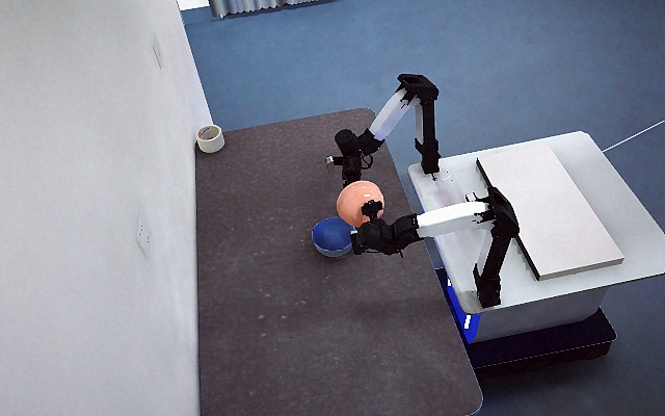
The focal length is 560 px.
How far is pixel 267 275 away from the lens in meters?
1.841

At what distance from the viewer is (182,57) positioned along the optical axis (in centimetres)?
243.5

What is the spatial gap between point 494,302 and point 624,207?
0.624 meters

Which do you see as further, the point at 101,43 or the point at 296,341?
the point at 296,341

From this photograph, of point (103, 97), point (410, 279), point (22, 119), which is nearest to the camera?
point (22, 119)

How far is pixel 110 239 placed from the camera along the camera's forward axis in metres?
1.108

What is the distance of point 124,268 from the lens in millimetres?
1157

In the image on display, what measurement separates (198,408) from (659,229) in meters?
1.548

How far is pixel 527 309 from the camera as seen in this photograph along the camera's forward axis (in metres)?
2.065

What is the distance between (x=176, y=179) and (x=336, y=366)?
0.797 m

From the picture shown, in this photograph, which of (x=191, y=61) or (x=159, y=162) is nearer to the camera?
(x=159, y=162)

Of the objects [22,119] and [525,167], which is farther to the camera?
[525,167]

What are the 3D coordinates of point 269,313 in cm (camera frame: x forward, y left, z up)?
(174.0, 19.7, -33.0)

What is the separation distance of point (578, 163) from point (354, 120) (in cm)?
89.0

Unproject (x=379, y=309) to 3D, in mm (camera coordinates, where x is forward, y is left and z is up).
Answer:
(1719, -146, -313)

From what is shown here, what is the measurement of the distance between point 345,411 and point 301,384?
14.7 centimetres

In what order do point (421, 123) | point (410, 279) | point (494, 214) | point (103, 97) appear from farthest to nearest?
point (421, 123)
point (410, 279)
point (494, 214)
point (103, 97)

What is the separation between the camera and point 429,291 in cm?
174.7

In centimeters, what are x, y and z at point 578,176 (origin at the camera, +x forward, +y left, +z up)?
(200.9, -88.8, 11.5)

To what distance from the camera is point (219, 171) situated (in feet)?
7.223

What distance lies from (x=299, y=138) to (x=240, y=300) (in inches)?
31.12

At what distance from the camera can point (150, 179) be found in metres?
1.502

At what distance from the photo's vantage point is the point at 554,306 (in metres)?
2.085
